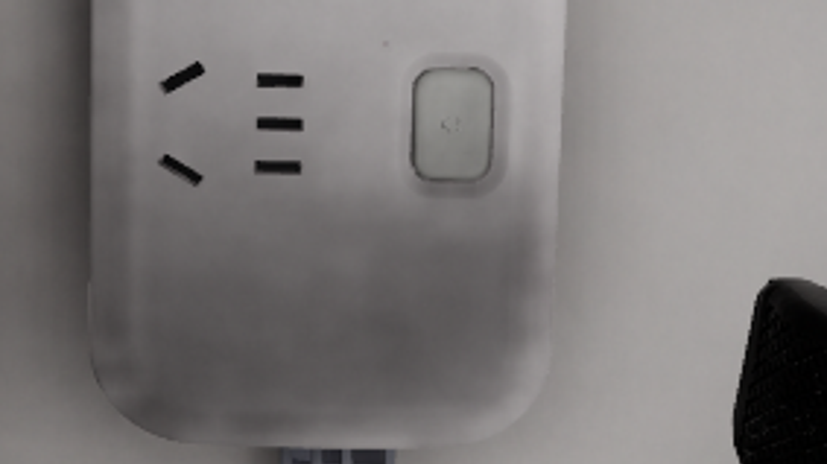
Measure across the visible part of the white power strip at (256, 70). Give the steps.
Real size: about 7.0 cm
Edges: (90, 68), (563, 76)
Size in the image = sqrt((563 - 90)^2 + (76 - 68)^2) = 473 px
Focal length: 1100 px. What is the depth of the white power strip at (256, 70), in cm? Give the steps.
Depth = focal length * real size / size in the image = 1100 * 7.0 / 473 = 16.3 cm
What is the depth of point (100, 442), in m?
0.19
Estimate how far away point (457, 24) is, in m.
0.16
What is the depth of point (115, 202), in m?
0.16
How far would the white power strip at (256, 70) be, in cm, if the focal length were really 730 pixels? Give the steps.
Depth = focal length * real size / size in the image = 730 * 7.0 / 473 = 10.8 cm
